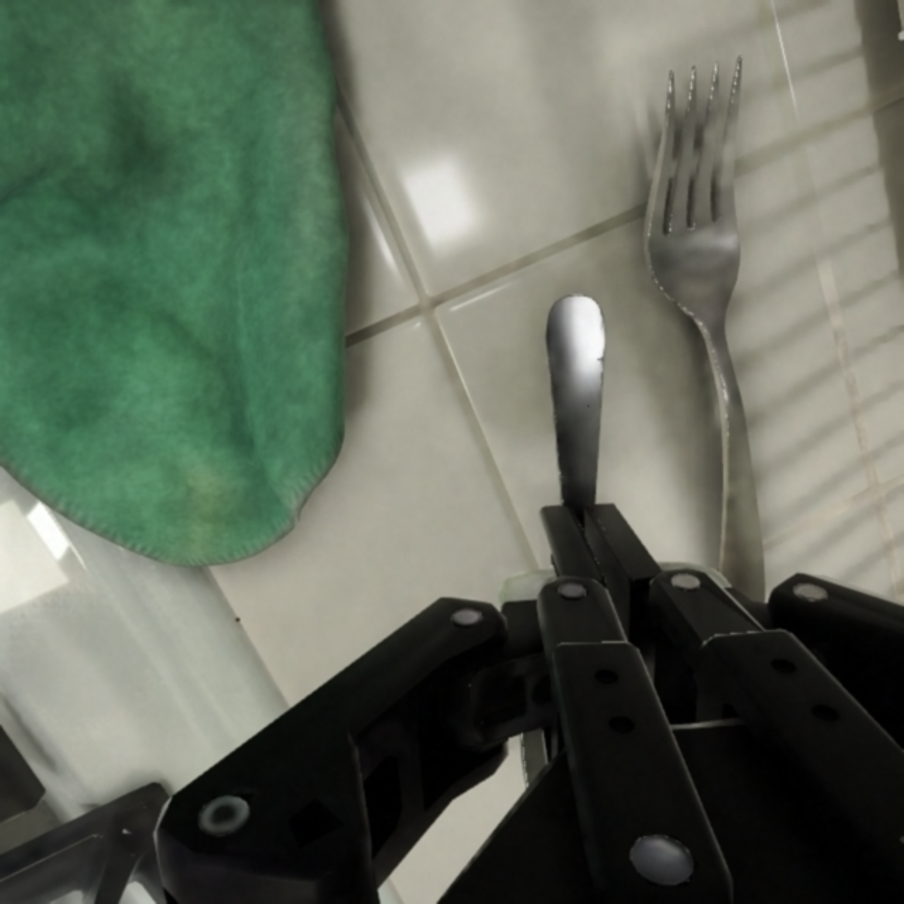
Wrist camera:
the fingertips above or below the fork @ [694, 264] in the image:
below
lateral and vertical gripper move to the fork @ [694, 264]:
right by 3.9 cm, up by 5.9 cm
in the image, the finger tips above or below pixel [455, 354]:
below
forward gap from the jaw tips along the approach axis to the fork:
4.8 cm
